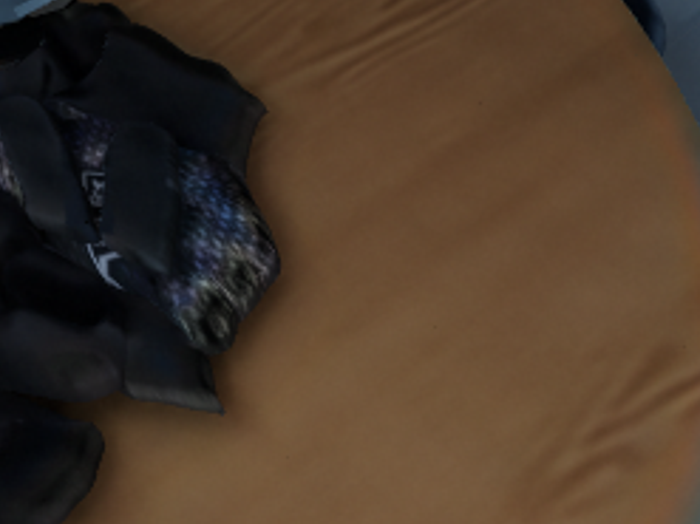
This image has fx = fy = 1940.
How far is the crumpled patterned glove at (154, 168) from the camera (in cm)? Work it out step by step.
True size: about 11.9 cm
Edge pixels: (51, 96), (280, 255)
Size in pixels = sqrt((280 - 51)^2 + (255 - 96)^2) = 279 px
Depth = focal length * true size / size in pixels = 1940 * 11.9 / 279 = 82.7 cm
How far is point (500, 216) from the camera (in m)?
0.869
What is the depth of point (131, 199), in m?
0.796
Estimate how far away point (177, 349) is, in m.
0.782
